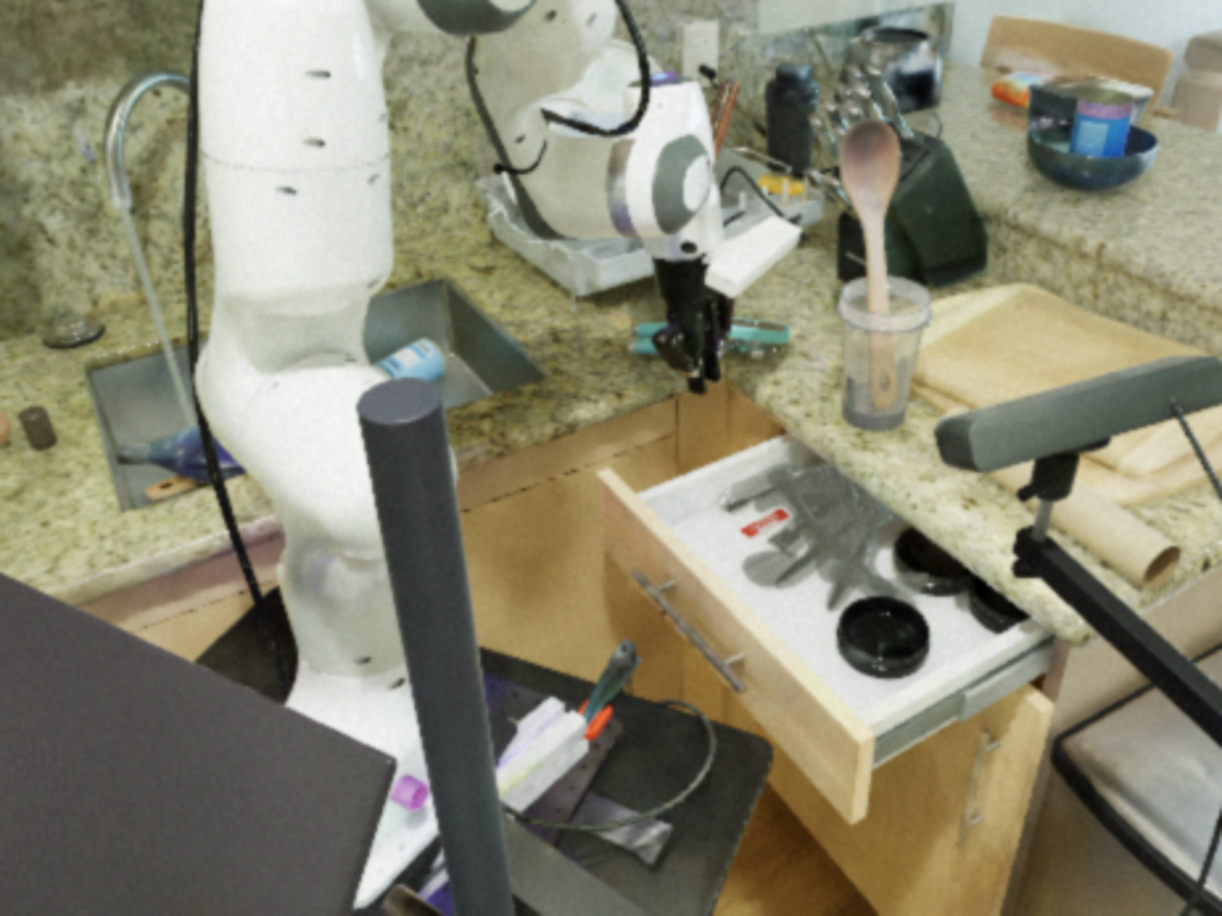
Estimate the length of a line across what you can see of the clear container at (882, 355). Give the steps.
Physical span ≈ 8.1 cm
Opposite edges: (842, 353), (917, 353)
Span in pixels = 917 − 842 = 75 px
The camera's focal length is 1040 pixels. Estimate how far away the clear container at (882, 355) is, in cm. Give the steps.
Distance from the camera = focal length × physical span ÷ span in pixels = 1040 × 8.1 ÷ 75 = 112.3 cm
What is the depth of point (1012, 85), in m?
1.830
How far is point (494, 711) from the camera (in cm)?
100.9
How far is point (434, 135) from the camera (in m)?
1.653
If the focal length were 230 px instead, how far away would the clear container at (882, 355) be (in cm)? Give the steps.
Distance from the camera = focal length × physical span ÷ span in pixels = 230 × 8.1 ÷ 75 = 24.8 cm
